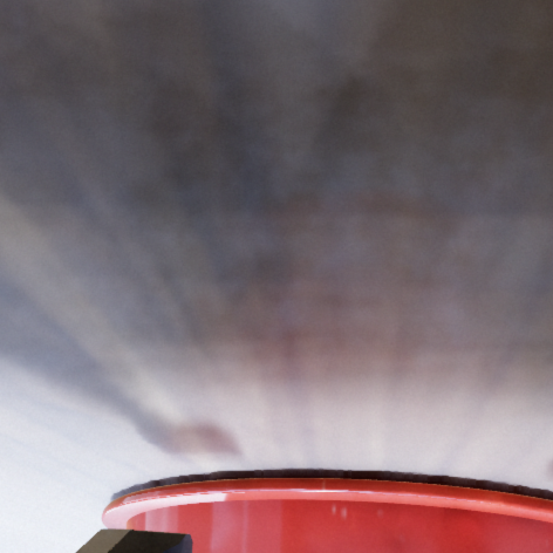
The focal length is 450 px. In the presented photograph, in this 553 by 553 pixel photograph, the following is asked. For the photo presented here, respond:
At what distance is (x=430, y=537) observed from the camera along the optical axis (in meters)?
0.095

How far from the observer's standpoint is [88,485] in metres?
0.134

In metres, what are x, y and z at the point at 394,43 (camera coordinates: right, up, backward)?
(0.007, 0.013, -0.023)

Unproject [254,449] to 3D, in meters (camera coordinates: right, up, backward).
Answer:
(-0.002, -0.030, -0.091)

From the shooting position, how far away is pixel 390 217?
0.112ft

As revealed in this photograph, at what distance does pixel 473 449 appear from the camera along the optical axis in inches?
3.04

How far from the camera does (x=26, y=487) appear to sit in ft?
0.473

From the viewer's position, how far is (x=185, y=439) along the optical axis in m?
0.091

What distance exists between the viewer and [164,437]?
9.1 cm

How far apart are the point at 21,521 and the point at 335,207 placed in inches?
8.34

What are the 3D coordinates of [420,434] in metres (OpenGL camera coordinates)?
(0.025, -0.024, -0.074)

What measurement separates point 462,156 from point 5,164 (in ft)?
0.111

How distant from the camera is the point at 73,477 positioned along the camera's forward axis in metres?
0.127

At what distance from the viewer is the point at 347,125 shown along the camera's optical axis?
2.8cm
